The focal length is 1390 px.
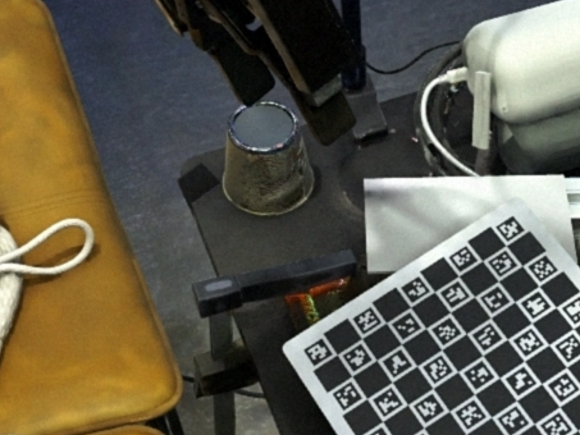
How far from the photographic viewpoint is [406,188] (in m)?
1.026

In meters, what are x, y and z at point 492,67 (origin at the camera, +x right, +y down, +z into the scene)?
(0.152, -0.113, 1.035)

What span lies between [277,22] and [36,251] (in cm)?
53.6

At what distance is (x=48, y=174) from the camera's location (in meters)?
1.143

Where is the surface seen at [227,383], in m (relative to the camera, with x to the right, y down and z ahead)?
(-0.047, 0.126, 1.067)

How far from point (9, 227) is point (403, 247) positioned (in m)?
0.323

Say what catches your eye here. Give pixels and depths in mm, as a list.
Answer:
- grey cup (259, 166): 1041 mm

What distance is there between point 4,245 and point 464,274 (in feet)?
1.165

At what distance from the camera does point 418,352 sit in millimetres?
935

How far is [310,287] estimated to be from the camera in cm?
101.8

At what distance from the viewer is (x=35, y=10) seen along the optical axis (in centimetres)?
122.8

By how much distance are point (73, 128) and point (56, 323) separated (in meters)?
0.205

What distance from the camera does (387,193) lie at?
102.4 cm

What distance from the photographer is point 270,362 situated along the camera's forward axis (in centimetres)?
100.1

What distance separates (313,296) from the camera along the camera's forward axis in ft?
3.350
